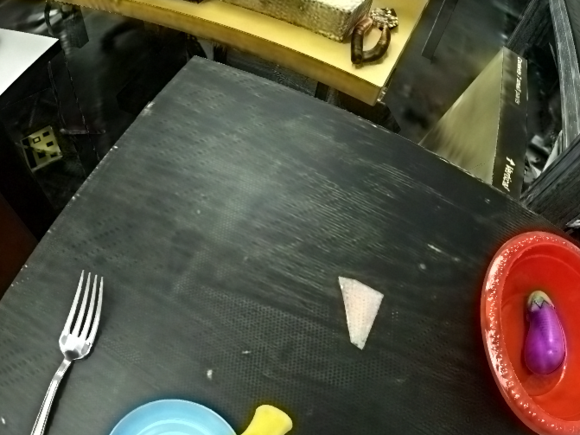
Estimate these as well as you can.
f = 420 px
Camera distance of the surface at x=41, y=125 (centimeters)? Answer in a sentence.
The surface at x=41, y=125 has a depth from the camera of 121.2 centimeters.
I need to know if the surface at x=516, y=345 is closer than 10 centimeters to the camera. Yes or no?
No.
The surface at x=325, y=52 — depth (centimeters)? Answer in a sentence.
The distance between the lens and the surface at x=325, y=52 is 43.6 centimeters.
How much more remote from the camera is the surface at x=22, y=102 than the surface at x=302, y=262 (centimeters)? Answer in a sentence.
The extra depth of the surface at x=22, y=102 over the surface at x=302, y=262 is 93.0 centimeters.
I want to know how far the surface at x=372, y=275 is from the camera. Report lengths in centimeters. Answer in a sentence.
The camera sees the surface at x=372, y=275 at a depth of 33.4 centimeters.
